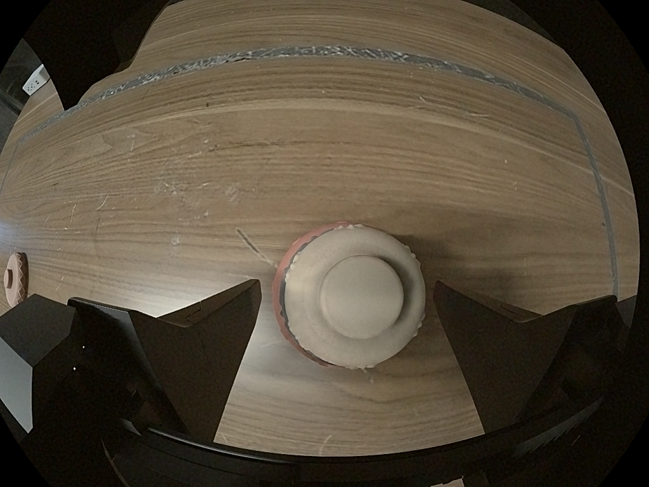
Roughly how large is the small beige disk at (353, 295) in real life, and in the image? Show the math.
Actual size: about 5.0 cm
Edges: (290, 264), (418, 328)
Apparent size = sqrt((418 - 290)^2 + (328 - 264)^2) = 143 px
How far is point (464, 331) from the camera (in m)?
0.082
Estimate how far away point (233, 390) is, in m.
0.139
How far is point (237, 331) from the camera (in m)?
0.085
